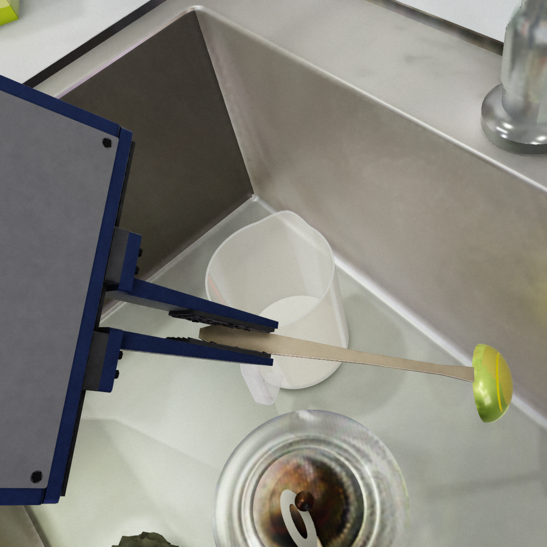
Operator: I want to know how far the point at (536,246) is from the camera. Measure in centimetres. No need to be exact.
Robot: 31
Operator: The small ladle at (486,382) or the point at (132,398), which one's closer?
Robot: small ladle at (486,382)
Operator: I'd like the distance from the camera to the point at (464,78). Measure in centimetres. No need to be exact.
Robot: 33
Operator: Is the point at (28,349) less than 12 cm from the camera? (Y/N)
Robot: N
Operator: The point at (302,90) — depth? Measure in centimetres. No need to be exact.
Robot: 40
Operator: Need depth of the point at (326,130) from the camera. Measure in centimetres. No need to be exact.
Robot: 41
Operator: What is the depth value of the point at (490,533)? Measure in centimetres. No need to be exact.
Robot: 39
